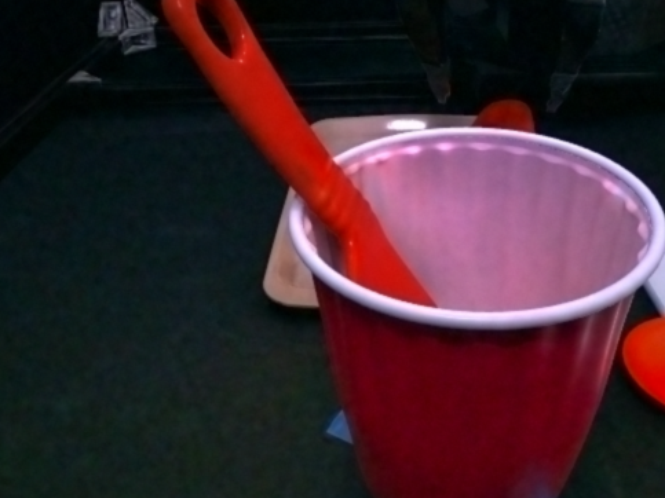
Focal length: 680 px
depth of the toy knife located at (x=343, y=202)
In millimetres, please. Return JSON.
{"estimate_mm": 196}

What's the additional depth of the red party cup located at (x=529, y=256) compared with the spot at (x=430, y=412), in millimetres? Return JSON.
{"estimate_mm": 61}

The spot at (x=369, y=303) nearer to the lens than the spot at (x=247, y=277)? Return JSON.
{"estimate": true}

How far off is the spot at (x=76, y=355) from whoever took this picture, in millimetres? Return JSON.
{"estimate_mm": 310}

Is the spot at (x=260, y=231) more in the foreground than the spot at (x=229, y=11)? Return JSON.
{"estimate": false}

